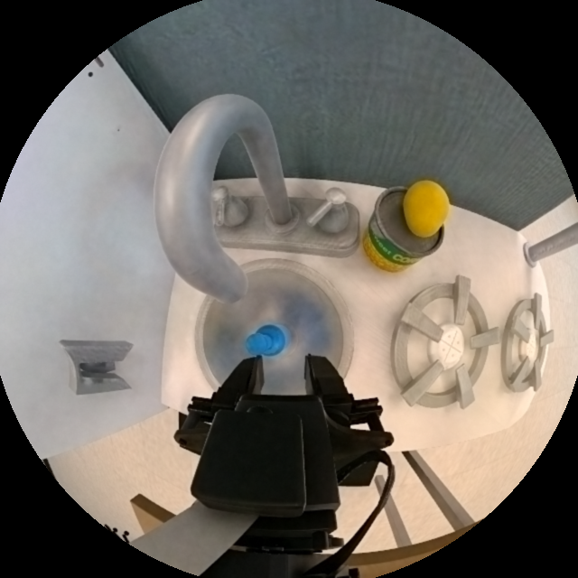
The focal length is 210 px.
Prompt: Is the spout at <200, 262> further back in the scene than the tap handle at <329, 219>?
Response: no

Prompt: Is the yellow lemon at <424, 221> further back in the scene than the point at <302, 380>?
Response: no

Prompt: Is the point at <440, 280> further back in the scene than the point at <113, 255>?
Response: yes

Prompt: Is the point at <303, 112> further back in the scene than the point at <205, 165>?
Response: yes

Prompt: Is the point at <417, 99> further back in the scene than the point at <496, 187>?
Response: no

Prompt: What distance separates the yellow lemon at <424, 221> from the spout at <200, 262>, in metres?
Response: 0.133 m

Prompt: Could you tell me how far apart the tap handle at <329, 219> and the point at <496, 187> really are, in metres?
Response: 0.214 m

